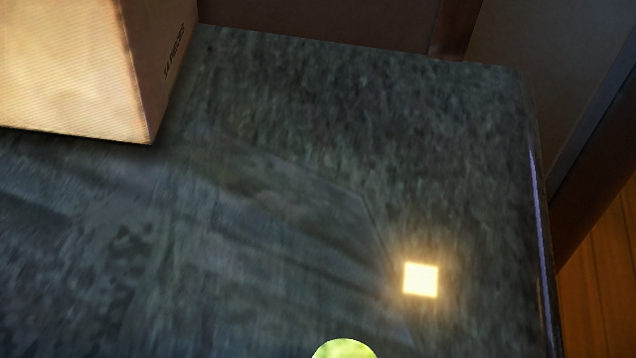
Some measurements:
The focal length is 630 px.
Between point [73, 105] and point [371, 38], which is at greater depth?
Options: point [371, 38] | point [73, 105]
point [371, 38]
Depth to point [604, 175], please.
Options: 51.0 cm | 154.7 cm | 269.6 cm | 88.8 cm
51.0 cm
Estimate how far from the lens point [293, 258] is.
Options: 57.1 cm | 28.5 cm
28.5 cm
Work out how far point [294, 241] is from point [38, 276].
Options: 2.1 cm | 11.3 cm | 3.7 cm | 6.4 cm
11.3 cm
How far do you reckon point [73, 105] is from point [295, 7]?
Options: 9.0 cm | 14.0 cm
14.0 cm
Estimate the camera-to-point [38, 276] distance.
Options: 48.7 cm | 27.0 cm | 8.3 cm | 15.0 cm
27.0 cm
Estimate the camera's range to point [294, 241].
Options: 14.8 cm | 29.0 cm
29.0 cm
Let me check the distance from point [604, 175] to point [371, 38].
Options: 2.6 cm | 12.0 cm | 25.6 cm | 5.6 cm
25.6 cm
